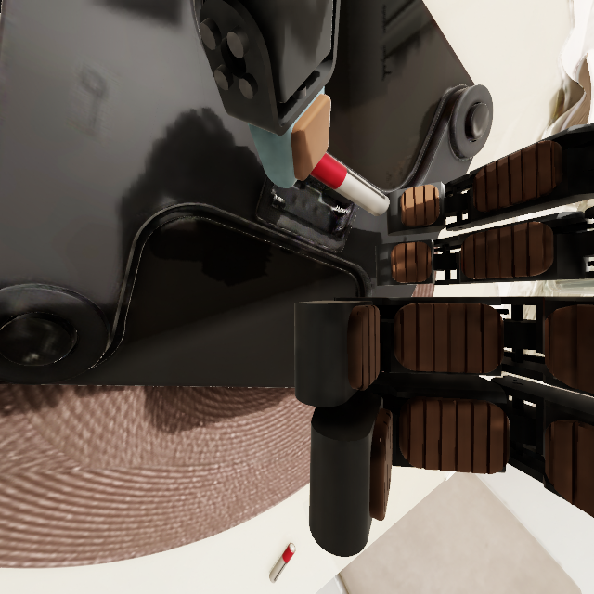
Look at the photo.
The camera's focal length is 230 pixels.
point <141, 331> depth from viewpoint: 12 centimetres
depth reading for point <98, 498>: 15 centimetres
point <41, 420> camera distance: 12 centimetres
